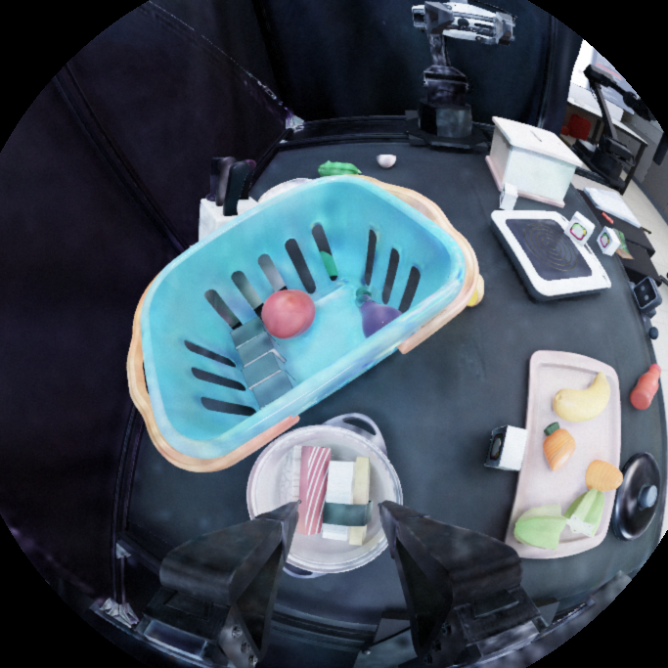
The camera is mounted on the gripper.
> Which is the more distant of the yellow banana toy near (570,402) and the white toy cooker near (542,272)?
white toy cooker
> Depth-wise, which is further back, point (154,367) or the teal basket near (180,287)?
teal basket near (180,287)
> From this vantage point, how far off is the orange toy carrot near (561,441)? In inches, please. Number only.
6.4
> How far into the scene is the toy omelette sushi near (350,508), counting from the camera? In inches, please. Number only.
6.7
